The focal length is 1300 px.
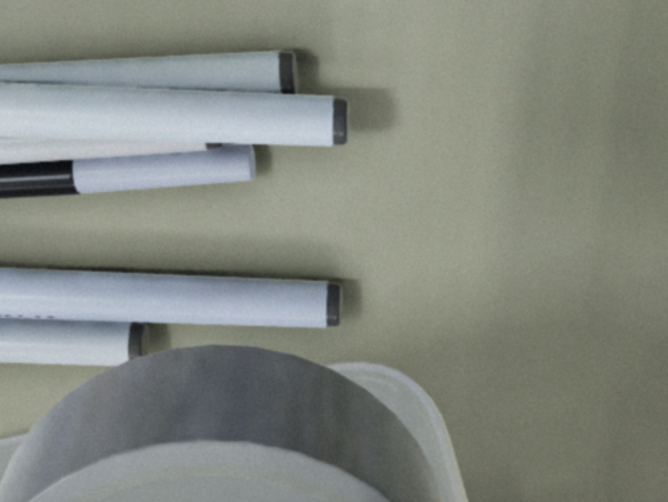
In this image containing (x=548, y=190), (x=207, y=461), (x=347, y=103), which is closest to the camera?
(x=207, y=461)

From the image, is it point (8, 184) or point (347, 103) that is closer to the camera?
point (347, 103)

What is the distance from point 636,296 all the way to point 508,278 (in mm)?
30

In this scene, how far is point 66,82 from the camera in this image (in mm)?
285

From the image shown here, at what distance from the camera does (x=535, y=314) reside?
1.002 feet

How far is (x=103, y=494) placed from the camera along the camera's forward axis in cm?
10.3

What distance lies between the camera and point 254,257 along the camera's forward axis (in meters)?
0.307

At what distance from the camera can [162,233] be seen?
1.007 feet

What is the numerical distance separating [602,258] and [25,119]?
0.435 feet

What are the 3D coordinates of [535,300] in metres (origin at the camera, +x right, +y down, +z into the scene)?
(0.047, 0.012, 0.304)

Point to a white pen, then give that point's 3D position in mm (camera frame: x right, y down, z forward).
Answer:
(319,305), at (-3, 12, 298)

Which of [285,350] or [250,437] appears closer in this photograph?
[250,437]

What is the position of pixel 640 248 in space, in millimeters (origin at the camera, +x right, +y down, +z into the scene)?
(71, -1, 297)

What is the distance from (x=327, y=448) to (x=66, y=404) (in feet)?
0.084

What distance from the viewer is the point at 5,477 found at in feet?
0.381

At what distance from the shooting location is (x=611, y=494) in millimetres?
320

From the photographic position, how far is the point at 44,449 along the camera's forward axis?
111 millimetres

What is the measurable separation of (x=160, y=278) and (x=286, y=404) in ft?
0.647
